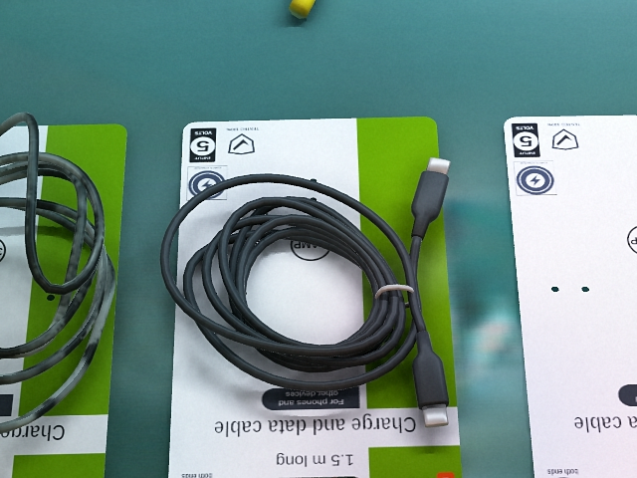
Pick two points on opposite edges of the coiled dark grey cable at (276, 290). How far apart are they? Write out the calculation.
Real size ~ 9.0 cm
Edges: (167, 290), (418, 292)
Size in the image = sqrt((418 - 167)**2 + (292 - 290)**2) = 251 px
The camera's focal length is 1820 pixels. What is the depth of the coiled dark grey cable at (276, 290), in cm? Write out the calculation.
Depth = focal length * real size / size in the image = 1820 * 9.0 / 251 = 65.3 cm
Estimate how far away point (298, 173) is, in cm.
70.4
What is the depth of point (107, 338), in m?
0.658
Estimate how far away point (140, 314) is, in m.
0.668
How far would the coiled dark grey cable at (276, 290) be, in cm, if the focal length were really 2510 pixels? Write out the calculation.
Depth = focal length * real size / size in the image = 2510 * 9.0 / 251 = 90.0 cm
